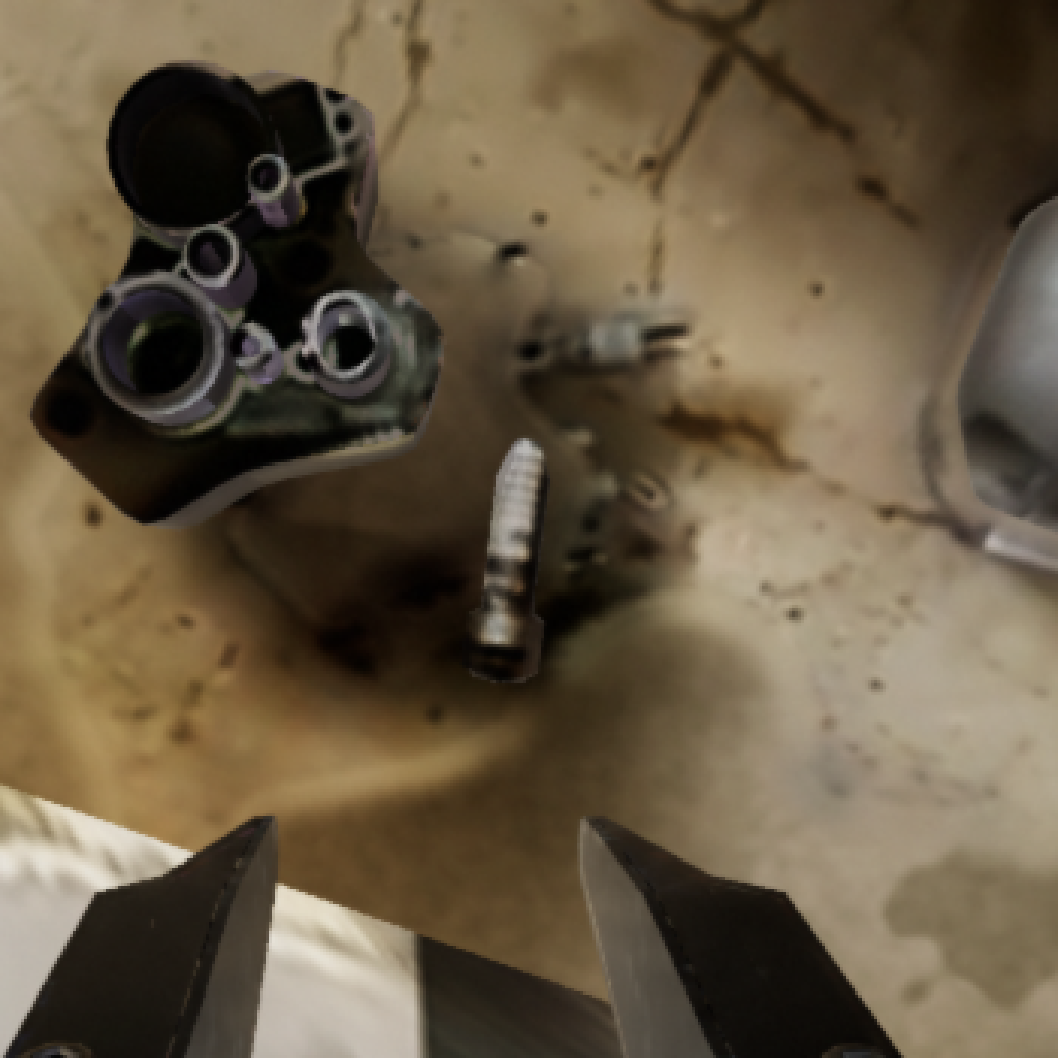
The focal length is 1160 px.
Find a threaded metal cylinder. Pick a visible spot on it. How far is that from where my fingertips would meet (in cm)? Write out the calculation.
Where the fingertips would meet: pixel (428, 839), depth ~ 13.7 cm
Threaded metal cylinder: pixel (515, 548), depth ~ 25.7 cm
Ahead = object depth - fingertip depth = 25.7 - 13.7 = 12.0 cm
Right of the fingertips ~ 2.6 cm
Down from the fingertips ~ -5.0 cm
Distance = sqrt(ahead**2 + right**2 + down**2) = sqrt(12.0**2 + 2.6**2 + (-5.0)**2) = 13.3 cm
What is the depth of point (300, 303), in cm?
24.6
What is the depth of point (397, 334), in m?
0.246
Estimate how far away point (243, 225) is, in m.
0.236
